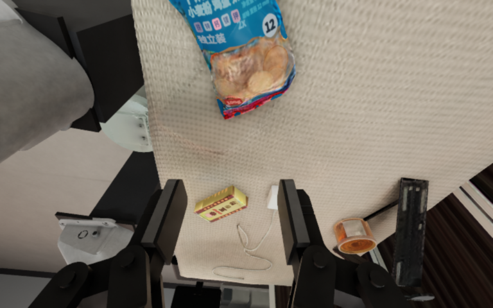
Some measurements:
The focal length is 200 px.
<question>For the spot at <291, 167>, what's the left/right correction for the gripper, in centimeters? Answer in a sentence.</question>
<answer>The sideways correction needed to align the end effector with the spot at <291, 167> is 9.7 centimeters right.</answer>
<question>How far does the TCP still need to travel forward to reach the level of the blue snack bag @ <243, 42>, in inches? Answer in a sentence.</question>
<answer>The along-axis distance from the fingertips to the blue snack bag @ <243, 42> works out to 6.7 inches.</answer>
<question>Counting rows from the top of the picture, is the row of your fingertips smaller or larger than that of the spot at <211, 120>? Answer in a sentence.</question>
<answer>The row number is larger for the fingertips.</answer>
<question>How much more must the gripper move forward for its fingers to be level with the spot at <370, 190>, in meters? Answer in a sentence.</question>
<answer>The approach depth from the fingertips to the spot at <370, 190> is about 0.212 meters.</answer>
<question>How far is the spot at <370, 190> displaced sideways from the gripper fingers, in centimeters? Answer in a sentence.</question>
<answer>Measured sideways from the fingers, the position of the spot at <370, 190> is 27.8 centimeters right.</answer>
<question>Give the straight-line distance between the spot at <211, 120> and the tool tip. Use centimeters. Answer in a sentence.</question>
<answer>Right now, the spot at <211, 120> is 23.7 centimeters from the gripper tips.</answer>
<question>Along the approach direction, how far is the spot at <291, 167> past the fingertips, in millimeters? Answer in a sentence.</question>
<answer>The spot at <291, 167> lies ahead of the gripper tips, along the gripper axis, by 216 millimeters.</answer>
